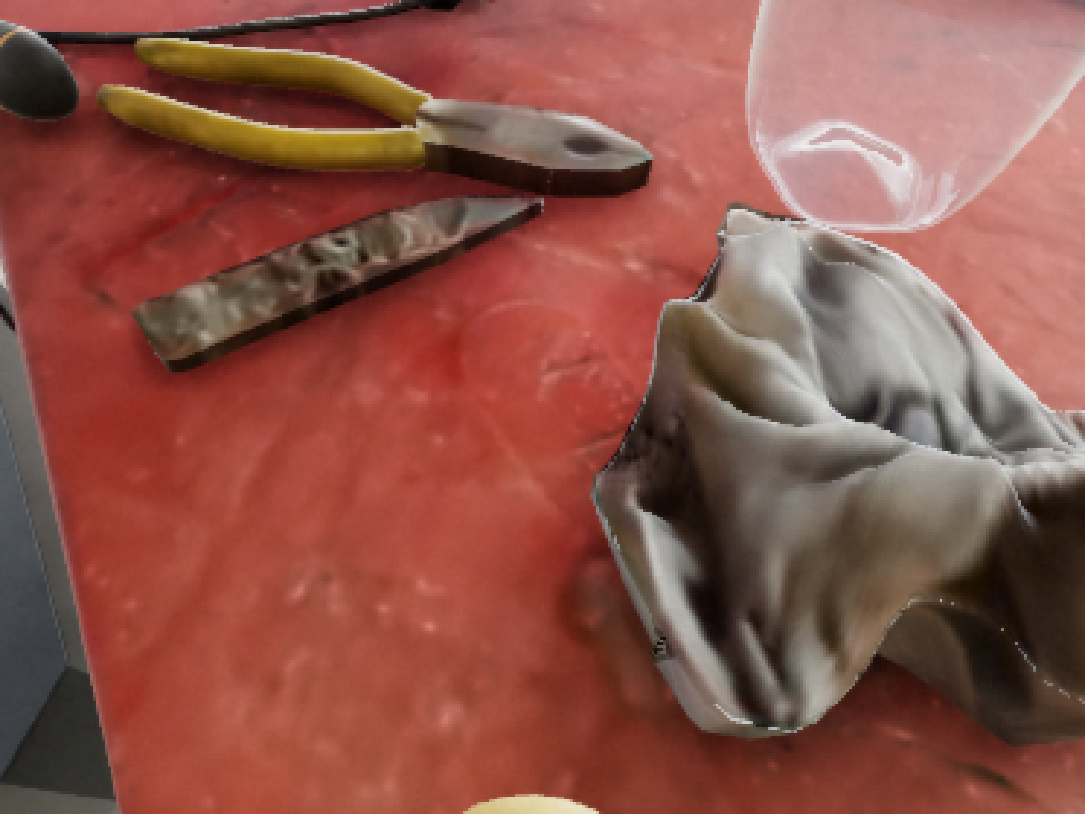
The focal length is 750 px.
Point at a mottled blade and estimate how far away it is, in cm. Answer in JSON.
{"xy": [196, 332], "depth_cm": 20.9}
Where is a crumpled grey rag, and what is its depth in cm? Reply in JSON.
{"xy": [1066, 588], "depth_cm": 14.5}
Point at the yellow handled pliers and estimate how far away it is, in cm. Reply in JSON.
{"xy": [577, 167], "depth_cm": 23.3}
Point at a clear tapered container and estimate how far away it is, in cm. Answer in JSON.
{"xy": [935, 42], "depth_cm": 18.2}
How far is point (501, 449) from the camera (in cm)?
20.2
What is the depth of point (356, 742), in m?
0.170
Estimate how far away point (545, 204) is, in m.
0.240
